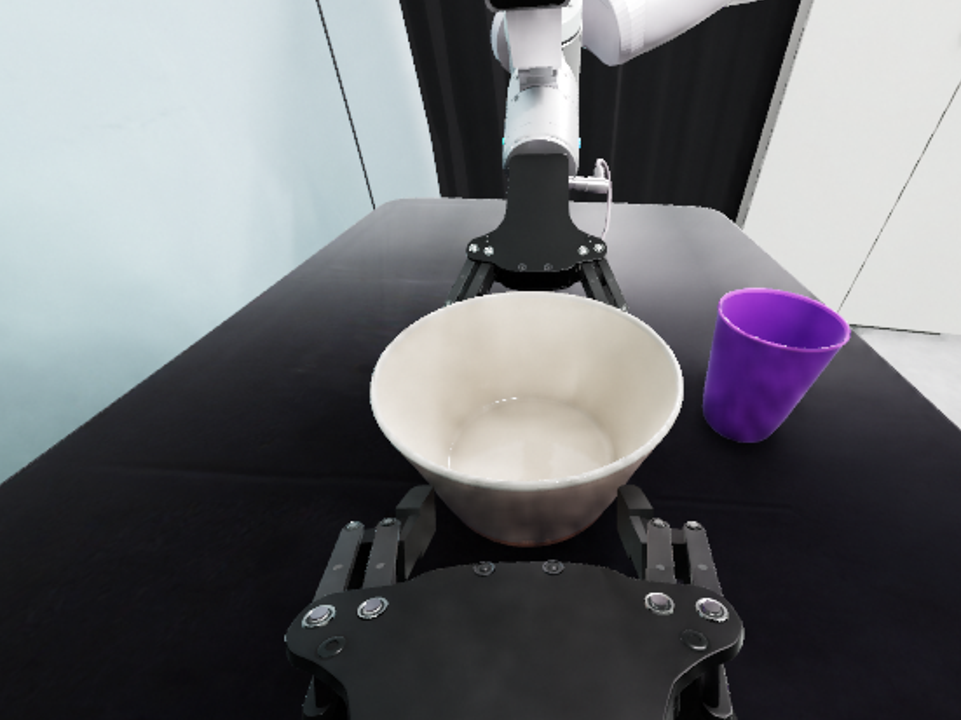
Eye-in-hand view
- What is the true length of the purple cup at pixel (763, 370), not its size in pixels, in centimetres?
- about 9.4 centimetres
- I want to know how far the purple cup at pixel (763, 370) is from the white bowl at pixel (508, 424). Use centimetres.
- about 14.1 centimetres
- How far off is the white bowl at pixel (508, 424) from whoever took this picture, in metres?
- about 0.221 metres
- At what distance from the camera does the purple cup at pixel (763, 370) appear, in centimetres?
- about 19.5 centimetres
